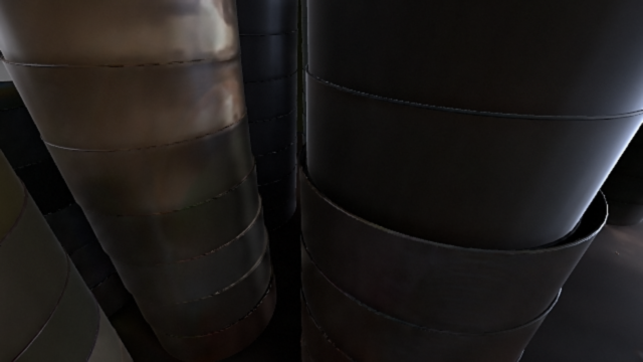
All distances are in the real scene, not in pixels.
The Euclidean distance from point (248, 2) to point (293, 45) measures 79 millimeters.
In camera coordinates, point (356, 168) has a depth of 118 millimeters.
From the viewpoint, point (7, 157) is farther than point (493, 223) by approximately 136 millimeters.
